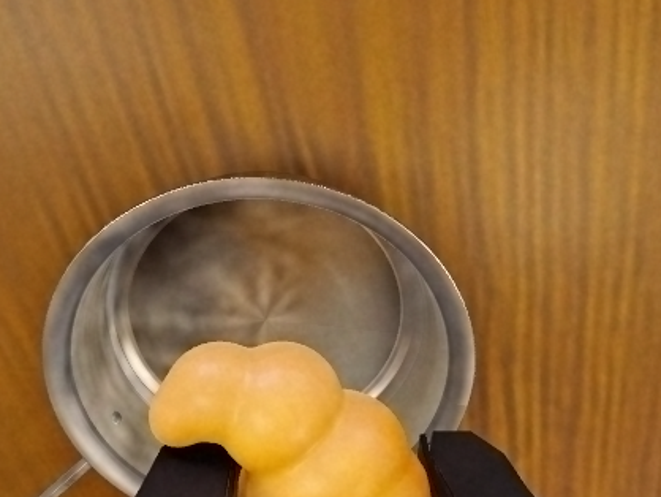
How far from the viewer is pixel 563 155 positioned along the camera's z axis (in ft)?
0.423

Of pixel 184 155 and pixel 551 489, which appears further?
pixel 551 489

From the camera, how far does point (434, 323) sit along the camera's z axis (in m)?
0.127

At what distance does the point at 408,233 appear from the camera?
0.100 metres

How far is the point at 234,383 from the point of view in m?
0.072

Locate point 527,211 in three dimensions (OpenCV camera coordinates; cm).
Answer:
(5.2, -1.0, 13.4)

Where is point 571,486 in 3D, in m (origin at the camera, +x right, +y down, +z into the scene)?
(0.083, 0.083, 0.177)

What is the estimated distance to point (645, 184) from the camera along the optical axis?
5.27 inches

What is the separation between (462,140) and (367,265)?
4.0 cm

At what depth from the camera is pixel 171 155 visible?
12.0 centimetres

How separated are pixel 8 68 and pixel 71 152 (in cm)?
2.3

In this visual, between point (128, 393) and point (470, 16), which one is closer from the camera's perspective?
point (470, 16)

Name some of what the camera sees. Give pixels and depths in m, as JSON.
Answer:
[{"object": "croissant", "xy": [351, 456], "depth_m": 0.072}]

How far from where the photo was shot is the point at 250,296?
0.136 m

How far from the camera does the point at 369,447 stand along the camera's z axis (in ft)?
0.239

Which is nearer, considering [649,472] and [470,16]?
[470,16]

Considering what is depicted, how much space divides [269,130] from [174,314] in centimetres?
5.9

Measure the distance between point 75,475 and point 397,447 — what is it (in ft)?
0.307
